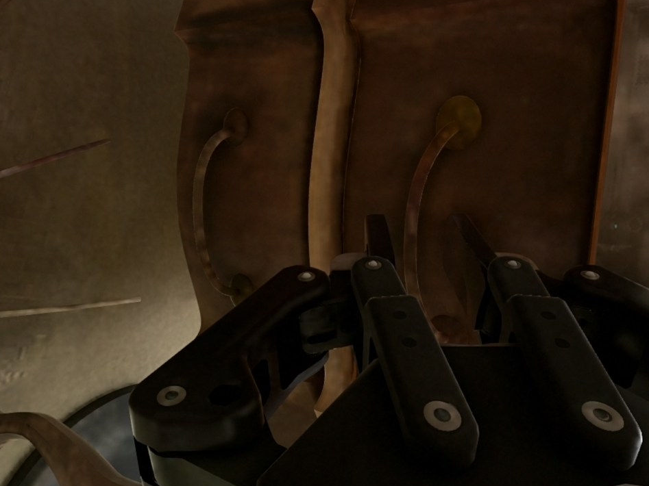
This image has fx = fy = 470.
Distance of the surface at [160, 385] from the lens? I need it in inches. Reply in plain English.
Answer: The distance between the lens and the surface at [160, 385] is 3.4 inches.
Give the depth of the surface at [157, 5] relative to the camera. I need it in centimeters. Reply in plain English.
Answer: The surface at [157, 5] appears at a camera distance of 61.1 centimeters.
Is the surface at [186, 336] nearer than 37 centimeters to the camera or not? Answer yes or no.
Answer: No
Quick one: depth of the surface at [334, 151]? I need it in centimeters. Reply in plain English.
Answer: Seen from the camera, the surface at [334, 151] lies at a depth of 20.5 centimeters.
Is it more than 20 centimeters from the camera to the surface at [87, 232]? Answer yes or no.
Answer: Yes
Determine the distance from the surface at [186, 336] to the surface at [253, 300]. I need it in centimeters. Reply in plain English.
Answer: Measured point to point, the surface at [186, 336] and the surface at [253, 300] are 64.7 centimeters apart.
